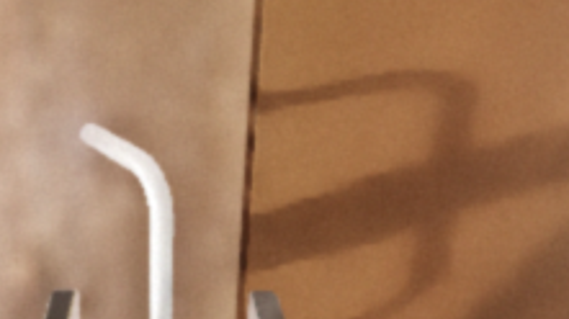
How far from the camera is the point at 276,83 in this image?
0.636 feet

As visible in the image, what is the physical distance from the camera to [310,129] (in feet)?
0.690

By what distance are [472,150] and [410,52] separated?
0.068 m

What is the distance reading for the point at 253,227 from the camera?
0.206m

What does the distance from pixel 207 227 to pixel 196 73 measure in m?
0.049

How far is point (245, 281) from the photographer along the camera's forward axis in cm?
21.2

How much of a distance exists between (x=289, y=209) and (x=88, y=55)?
0.308ft

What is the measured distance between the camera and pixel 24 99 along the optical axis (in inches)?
5.46

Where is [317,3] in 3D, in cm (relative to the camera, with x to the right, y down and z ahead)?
(0.9, -4.7, 19.6)

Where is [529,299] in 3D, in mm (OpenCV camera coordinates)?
(126, 75, 369)

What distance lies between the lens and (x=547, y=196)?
1.126ft

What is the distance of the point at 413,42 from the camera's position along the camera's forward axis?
0.233 metres

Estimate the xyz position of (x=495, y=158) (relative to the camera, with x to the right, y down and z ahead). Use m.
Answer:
(0.088, 0.000, 0.297)

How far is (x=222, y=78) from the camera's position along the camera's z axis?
0.179 m

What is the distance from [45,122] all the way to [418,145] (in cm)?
15.4

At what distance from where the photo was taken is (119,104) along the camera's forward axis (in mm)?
157
